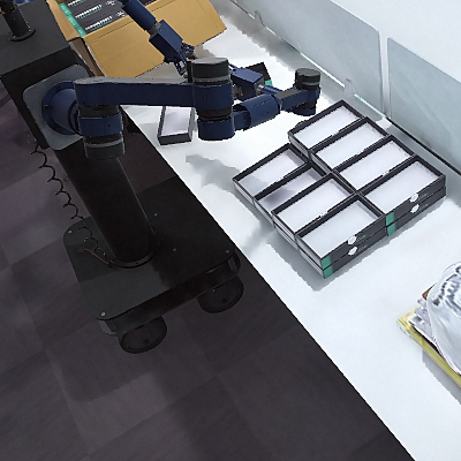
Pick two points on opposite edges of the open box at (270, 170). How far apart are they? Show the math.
True span ≈ 20.8 cm
Opposite edges: (242, 194), (296, 149)
Span in pixels = √((296 - 242)² + (194 - 149)²) = 70 px
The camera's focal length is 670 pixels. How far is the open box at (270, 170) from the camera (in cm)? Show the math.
Distance = focal length · true span / span in pixels = 670 · 20.8 / 70 = 199.1 cm
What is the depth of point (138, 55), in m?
2.18
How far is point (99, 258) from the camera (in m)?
2.32
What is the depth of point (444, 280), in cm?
141.0
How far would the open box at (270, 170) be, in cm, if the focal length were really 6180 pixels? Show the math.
Distance = focal length · true span / span in pixels = 6180 · 20.8 / 70 = 1836.3 cm
